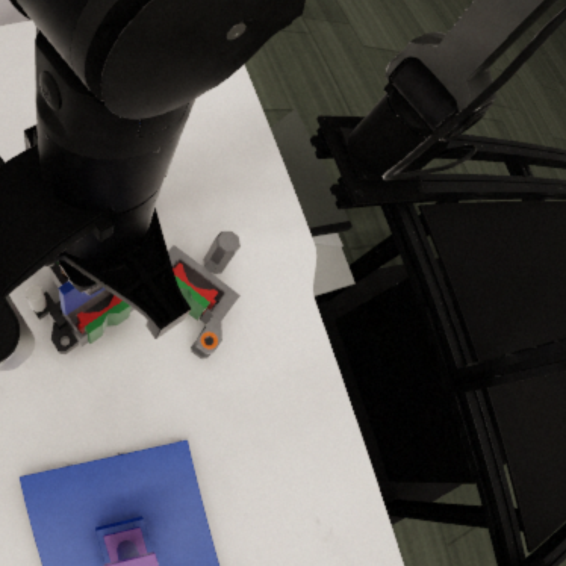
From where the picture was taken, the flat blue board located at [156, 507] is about 33.5 cm away.
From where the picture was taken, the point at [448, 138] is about 43.8 cm away.
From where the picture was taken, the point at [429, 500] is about 99.4 cm away.
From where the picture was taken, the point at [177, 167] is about 47.0 cm away.
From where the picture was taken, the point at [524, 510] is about 50.3 cm away.
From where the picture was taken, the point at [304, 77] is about 168.9 cm away.
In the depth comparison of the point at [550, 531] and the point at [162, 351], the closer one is the point at [162, 351].
